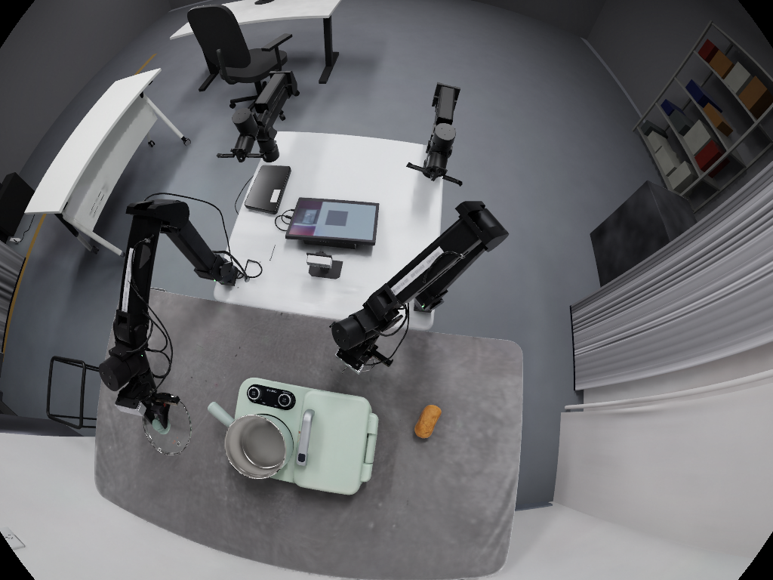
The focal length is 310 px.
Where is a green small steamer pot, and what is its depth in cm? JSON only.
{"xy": [254, 439], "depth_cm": 70.2}
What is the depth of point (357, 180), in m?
1.045
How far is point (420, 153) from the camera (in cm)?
110.3
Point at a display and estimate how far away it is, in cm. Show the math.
Pixel: (362, 223)
Edge pixels: (291, 218), (377, 227)
Apparent span = √((377 - 291)² + (227 - 218)²) = 86 px
Actual span ≈ 27.3 cm
Distance from the camera = focal length · actual span / apparent span = 310 · 27.3 / 86 = 98.4 cm
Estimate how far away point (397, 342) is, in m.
0.883
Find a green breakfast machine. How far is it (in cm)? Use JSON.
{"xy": [340, 434], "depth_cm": 69.8}
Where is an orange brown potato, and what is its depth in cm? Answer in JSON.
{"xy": [428, 424], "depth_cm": 75.8}
